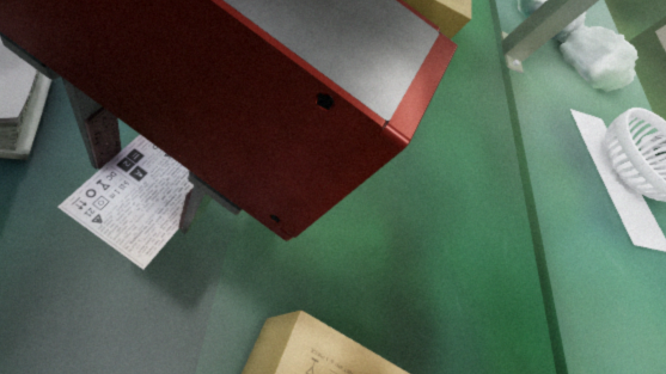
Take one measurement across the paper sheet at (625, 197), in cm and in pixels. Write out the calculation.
Real span ≈ 25.4 cm
Edges: (580, 112), (654, 249)
Apparent span = √((654 − 580)² + (249 − 112)²) = 156 px
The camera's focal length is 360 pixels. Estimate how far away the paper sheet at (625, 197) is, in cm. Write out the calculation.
Distance from the camera = focal length × real span / apparent span = 360 × 25.4 / 156 = 58.6 cm
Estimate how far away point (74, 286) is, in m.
0.30
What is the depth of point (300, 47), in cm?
7.5
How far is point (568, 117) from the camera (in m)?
0.65
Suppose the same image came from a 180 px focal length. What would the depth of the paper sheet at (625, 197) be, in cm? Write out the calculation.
Distance from the camera = focal length × real span / apparent span = 180 × 25.4 / 156 = 29.3 cm
